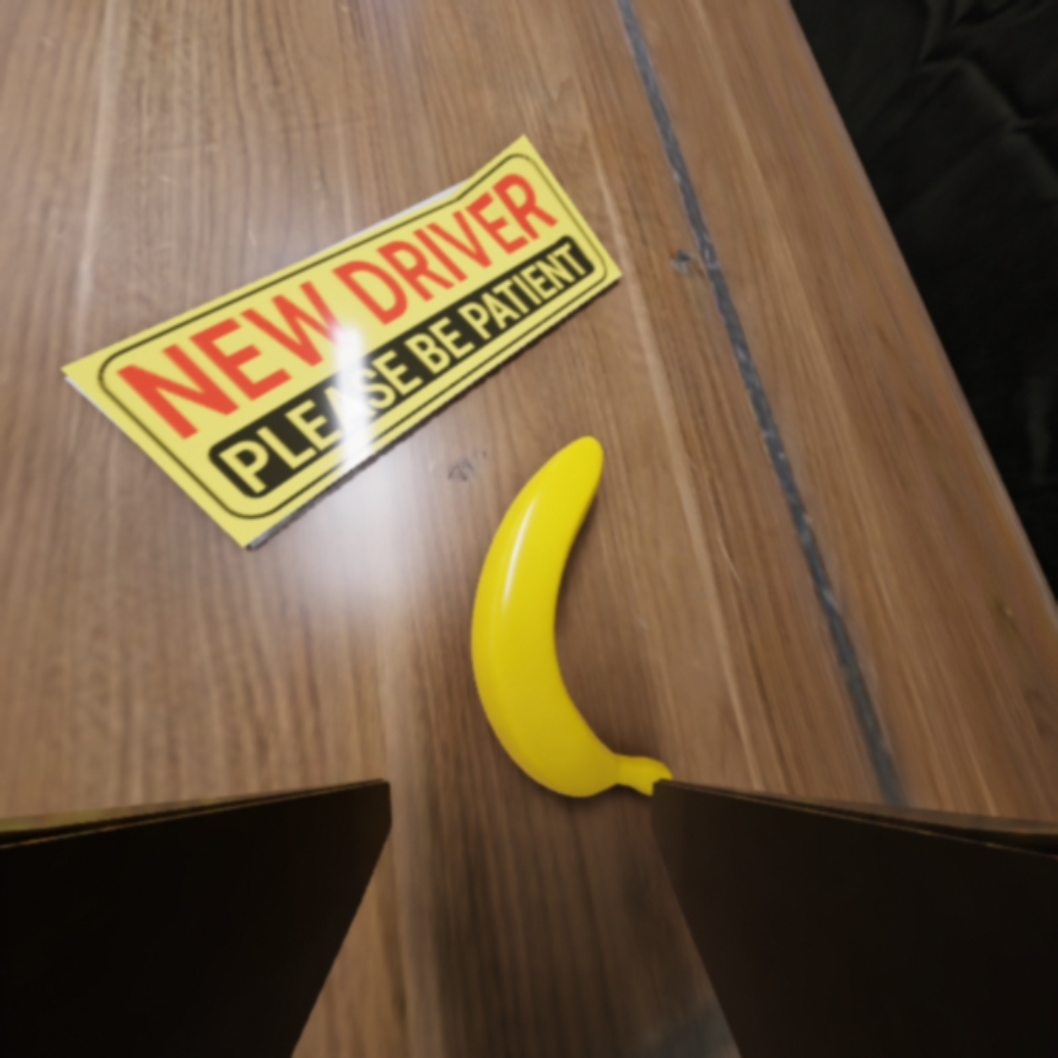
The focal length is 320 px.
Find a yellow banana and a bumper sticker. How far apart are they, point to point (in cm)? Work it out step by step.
Yellow banana: pixel (534, 552), depth ~ 12.9 cm
Bumper sticker: pixel (215, 424), depth ~ 13.8 cm
Gap in the image plane ~ 14.7 cm
Depth gap = 13.8 - 12.9 = 0.9 cm
Distance = sqrt(gap in the image plane**2 + depth gap**2) = sqrt(14.7**2 + 0.9**2) = 14.7 cm
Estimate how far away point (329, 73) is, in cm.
19.7
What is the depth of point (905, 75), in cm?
31.8
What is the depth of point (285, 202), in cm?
17.2
